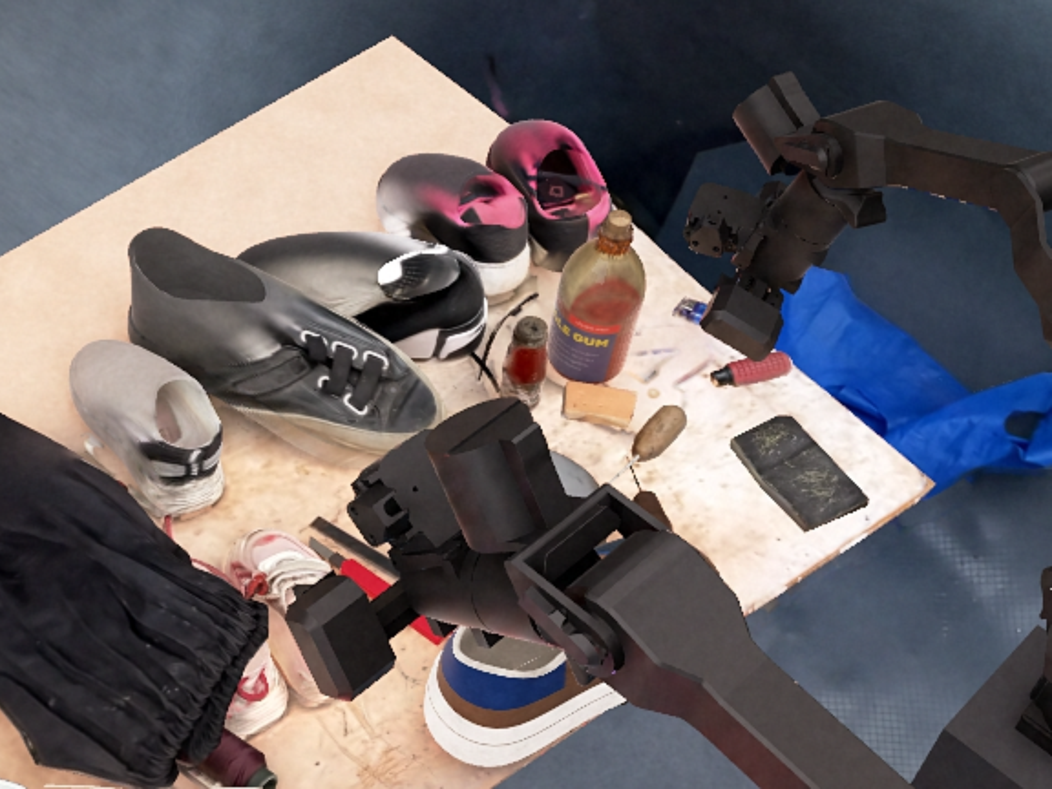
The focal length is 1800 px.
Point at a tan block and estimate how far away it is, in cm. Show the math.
Pixel: (594, 399)
Endpoints: (562, 399), (633, 410)
Span in pixels = sqrt((633 - 562)^2 + (410 - 399)^2) = 72 px
Physical span: about 6.2 cm
Depth = focal length * physical span / span in pixels = 1800 * 6.2 / 72 = 155.0 cm
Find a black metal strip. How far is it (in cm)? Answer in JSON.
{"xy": [351, 541], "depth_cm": 146.3}
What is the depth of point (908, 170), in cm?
132.9
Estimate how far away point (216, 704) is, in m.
1.284
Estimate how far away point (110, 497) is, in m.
1.379
